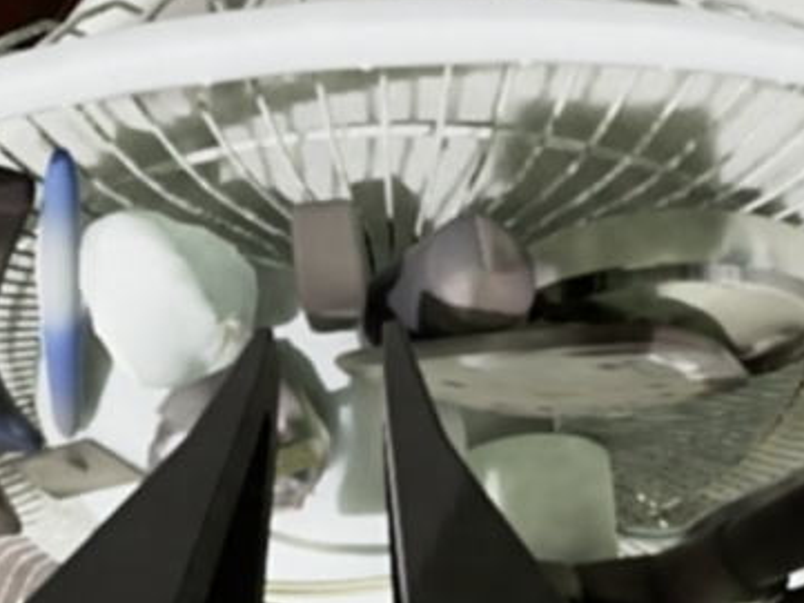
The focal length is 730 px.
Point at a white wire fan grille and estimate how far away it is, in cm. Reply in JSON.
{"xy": [413, 23], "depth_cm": 4.8}
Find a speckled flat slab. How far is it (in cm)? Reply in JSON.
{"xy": [497, 377], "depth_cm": 16.4}
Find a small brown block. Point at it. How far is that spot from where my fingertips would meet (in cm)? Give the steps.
Where the fingertips would meet: at (329, 346), depth ~ 13.2 cm
Small brown block: at (321, 268), depth ~ 13.6 cm
Ahead = object depth - fingertip depth = 13.6 - 13.2 = 0.4 cm
Right of the fingertips ~ -0.2 cm
Down from the fingertips ~ -1.4 cm
Straight-line distance = sqrt(ahead**2 + right**2 + down**2) = sqrt(0.4**2 + (-0.2)**2 + (-1.4)**2) = 1.5 cm
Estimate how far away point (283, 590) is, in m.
0.196
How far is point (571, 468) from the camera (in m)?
0.240
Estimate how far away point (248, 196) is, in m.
0.174
